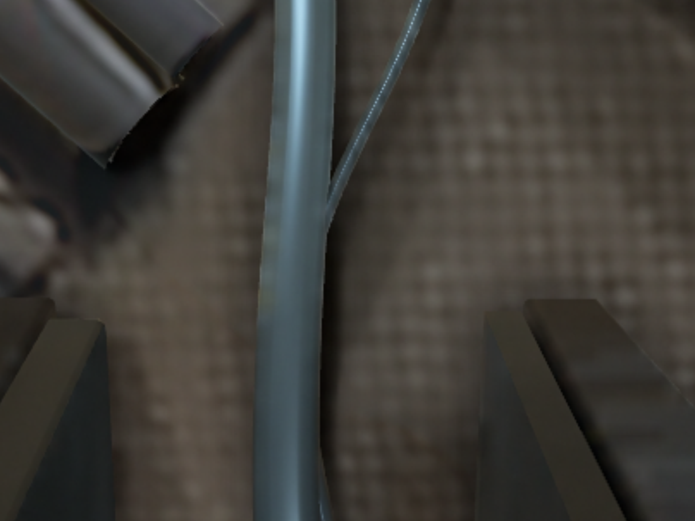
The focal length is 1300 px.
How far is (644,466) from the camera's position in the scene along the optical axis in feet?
0.169

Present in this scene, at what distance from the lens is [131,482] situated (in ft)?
0.251

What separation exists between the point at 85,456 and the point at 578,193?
3.2 centimetres

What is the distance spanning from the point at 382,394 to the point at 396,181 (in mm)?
13

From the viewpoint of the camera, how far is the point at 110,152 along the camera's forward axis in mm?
71

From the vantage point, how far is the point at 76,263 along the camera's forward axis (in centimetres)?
7.5

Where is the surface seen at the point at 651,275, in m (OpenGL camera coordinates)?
(0.018, -0.001, -0.076)

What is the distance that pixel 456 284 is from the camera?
0.249 feet

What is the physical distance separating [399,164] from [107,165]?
17 millimetres

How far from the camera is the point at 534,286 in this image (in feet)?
0.250

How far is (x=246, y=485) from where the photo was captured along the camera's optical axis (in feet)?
0.252

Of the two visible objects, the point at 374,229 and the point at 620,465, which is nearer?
the point at 620,465

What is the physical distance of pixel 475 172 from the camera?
0.248ft

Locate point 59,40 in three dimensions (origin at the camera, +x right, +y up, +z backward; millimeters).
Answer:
(-16, 12, -70)

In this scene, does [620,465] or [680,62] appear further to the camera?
[680,62]

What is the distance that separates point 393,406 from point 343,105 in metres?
0.018

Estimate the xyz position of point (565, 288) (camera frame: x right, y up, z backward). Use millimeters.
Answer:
(13, -2, -76)

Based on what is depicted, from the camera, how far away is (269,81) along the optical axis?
0.075 meters

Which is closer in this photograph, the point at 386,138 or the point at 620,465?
the point at 620,465
